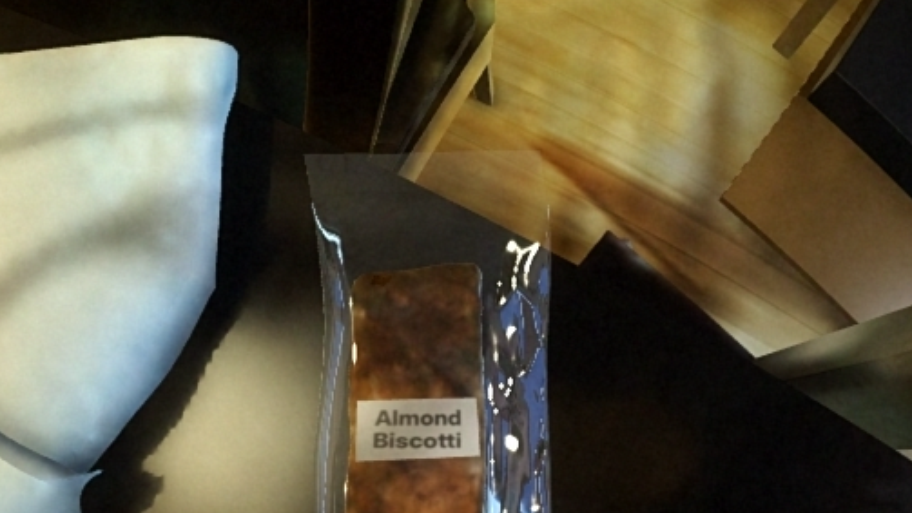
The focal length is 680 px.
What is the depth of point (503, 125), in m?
0.948
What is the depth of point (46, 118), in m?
0.126
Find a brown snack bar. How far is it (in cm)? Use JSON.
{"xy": [470, 457], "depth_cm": 11.4}
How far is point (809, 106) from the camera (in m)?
0.851
